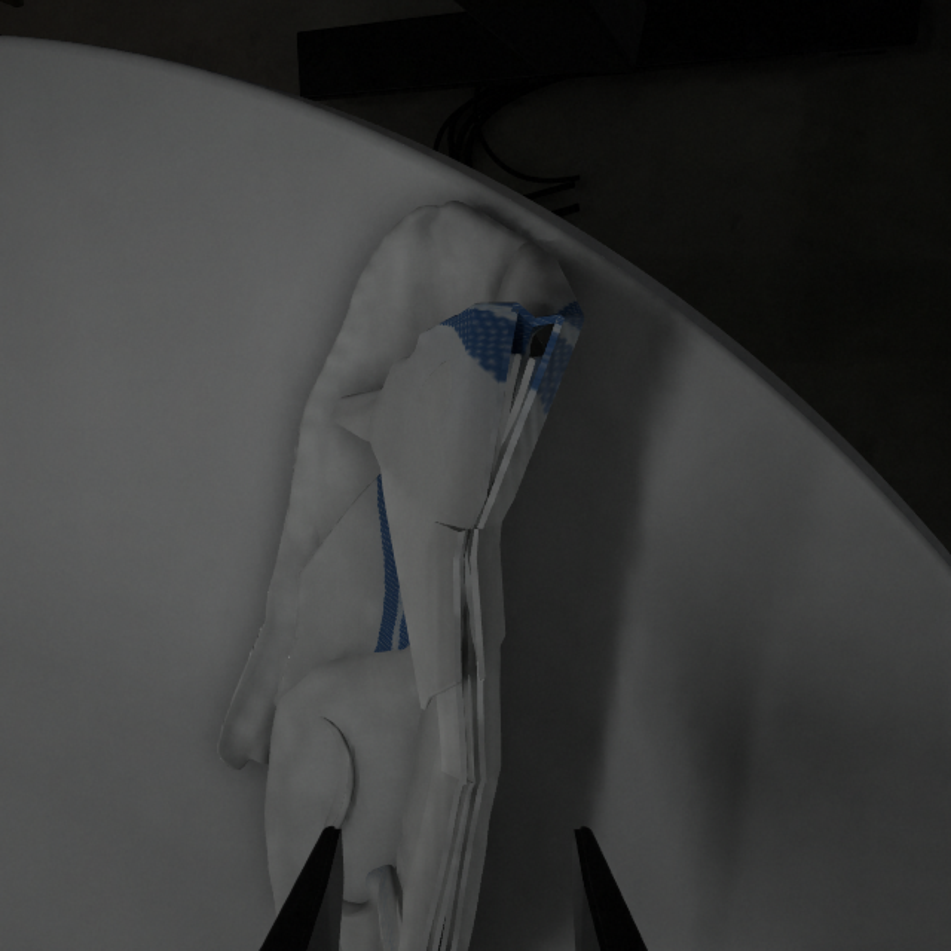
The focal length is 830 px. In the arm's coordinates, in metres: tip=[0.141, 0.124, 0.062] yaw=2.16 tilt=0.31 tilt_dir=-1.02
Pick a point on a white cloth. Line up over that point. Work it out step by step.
White cloth: at (495, 309)
Spot straight below the gripper: (574, 615)
Error right in the image ~ -0.004 m
Error up in the image ~ 0.092 m
Image right, in the arm's axes = (cos(yaw), sin(yaw)) = (cos(2.16), sin(2.16)) = (-0.556, 0.831)
Image up, in the arm's axes = (-sin(yaw), cos(yaw)) = (-0.831, -0.556)
Move = error right * image right + error up * image up = -0.004 * (-0.556, 0.831) + 0.092 * (-0.831, -0.556) = (-0.074, -0.054) m
New position = tip + move = (0.141, 0.124) + (-0.074, -0.054) = (0.067, 0.070) m
Distance to move = sqrt((-0.074)**2 + (-0.054)**2) = 0.092 m
Lined up before moving (within 0.02 m)? 0.092 >= 0.02, so no
